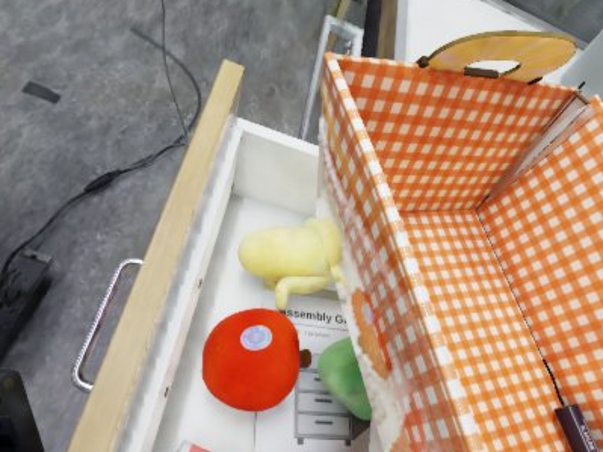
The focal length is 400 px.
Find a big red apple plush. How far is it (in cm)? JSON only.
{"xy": [263, 340], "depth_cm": 30.0}
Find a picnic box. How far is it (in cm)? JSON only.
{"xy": [502, 219], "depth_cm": 29.0}
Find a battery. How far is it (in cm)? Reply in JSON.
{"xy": [570, 428], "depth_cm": 23.8}
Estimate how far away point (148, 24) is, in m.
1.514
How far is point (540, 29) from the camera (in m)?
0.500
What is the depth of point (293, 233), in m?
0.367
